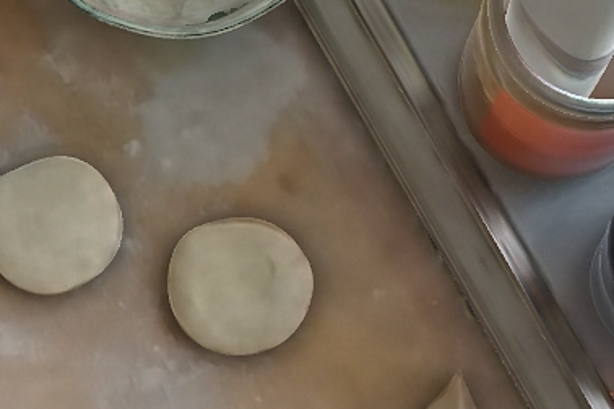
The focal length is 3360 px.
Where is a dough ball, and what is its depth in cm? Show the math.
Position in the image: (220, 286)
Edge pixels: (167, 286), (313, 286)
Apparent size = 313 - 167 = 146 px
Real size: about 6.1 cm
Distance = focal length * real size / apparent size = 3360 * 6.1 / 146 = 140.4 cm
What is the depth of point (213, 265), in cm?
139.1
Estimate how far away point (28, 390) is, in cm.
139.8
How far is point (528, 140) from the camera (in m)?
1.36
